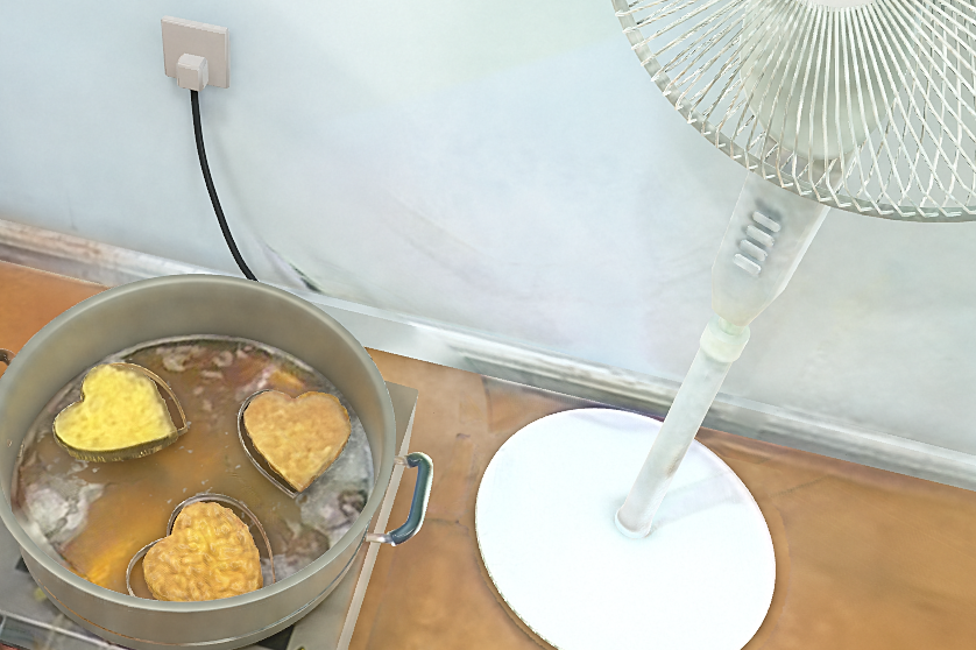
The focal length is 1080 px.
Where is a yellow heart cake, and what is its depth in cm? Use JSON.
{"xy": [113, 412], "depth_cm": 122.9}
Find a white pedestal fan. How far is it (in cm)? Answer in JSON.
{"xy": [680, 541], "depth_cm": 140.4}
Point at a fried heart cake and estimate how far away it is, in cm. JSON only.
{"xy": [305, 426], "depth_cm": 124.0}
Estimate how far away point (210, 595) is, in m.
1.085
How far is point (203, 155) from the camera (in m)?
1.378
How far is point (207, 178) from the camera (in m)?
1.382
